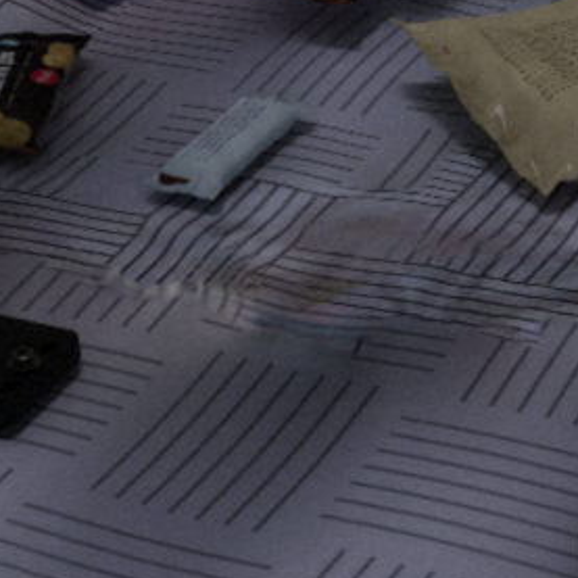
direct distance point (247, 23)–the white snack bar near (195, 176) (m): 0.21
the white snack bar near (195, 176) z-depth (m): 1.38
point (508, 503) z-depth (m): 1.15
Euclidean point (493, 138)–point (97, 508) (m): 0.32
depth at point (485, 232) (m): 1.34
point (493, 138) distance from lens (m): 1.38
